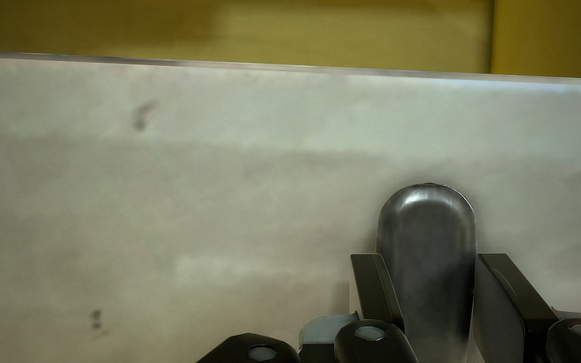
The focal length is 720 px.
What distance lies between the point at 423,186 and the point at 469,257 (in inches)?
0.78

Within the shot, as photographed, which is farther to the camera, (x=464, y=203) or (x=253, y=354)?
(x=464, y=203)

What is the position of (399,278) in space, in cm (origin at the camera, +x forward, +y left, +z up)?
(16.6, -2.5, -2.2)

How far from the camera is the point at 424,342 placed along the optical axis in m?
0.164

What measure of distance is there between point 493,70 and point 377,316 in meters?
0.297

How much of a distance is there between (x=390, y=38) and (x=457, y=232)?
25.9 centimetres

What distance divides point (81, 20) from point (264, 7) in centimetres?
10.5

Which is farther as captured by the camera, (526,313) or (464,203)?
(464,203)

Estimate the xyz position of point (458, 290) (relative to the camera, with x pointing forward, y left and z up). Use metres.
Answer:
(0.165, -0.039, -0.025)

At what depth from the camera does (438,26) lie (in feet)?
1.329

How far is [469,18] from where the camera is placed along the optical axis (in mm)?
404

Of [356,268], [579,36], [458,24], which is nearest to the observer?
[356,268]

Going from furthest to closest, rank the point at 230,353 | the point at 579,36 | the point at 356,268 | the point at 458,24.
1. the point at 458,24
2. the point at 579,36
3. the point at 356,268
4. the point at 230,353

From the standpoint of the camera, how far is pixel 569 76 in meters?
0.280

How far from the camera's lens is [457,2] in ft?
1.326

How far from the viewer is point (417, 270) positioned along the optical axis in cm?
16.6

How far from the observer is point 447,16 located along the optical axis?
0.405 metres

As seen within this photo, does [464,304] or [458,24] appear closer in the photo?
[464,304]

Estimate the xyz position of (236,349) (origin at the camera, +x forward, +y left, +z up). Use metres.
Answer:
(0.114, 0.009, -0.027)

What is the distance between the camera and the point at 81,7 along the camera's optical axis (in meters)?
0.412

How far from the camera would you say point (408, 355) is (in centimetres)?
11.2

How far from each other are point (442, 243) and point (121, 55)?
293 mm

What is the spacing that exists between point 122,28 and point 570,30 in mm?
246
